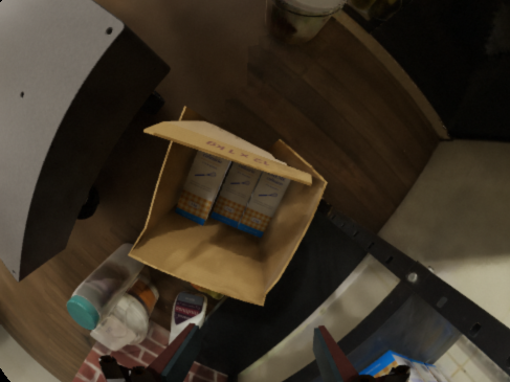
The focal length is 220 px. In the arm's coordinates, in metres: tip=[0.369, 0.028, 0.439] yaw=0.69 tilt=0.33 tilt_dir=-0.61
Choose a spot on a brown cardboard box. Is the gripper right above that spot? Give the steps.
Brown cardboard box: at (242, 269)
Spot straight below the gripper: (249, 195)
Offset right in the picture ≈ -0.018 m
Offset up in the picture ≈ -0.089 m
Picture right, in the arm's axes = (cos(yaw), sin(yaw)) = (cos(0.69), sin(0.69)) = (0.771, 0.637)
Picture up, in the arm's axes = (-sin(yaw), cos(yaw)) = (-0.637, 0.771)
Move = offset right · picture right + offset up · picture up = -0.018 · (0.771, 0.637) + (-0.089) · (-0.637, 0.771) = (0.043, -0.080) m
Target = tip + move = (0.369, 0.028) + (0.043, -0.080) = (0.412, -0.052) m
Distance to move = √(0.043² + (-0.080)²) = 0.091 m
Lined up (within 0.02 m)? 0.091 ≥ 0.02, so no
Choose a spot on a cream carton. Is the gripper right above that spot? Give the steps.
Cream carton: at (418, 366)
Spot straight below the gripper: (249, 195)
Offset right in the picture ≈ 0.237 m
Offset up in the picture ≈ -0.176 m
Picture right, in the arm's axes = (cos(yaw), sin(yaw)) = (cos(0.69), sin(0.69)) = (0.771, 0.637)
Picture up, in the arm's axes = (-sin(yaw), cos(yaw)) = (-0.637, 0.771)
Move = offset right · picture right + offset up · picture up = 0.237 · (0.771, 0.637) + (-0.176) · (-0.637, 0.771) = (0.295, 0.015) m
Target = tip + move = (0.369, 0.028) + (0.295, 0.015) = (0.664, 0.043) m
Distance to move = √(0.295² + 0.015²) = 0.295 m
Lined up (within 0.02 m)? 0.295 ≥ 0.02, so no
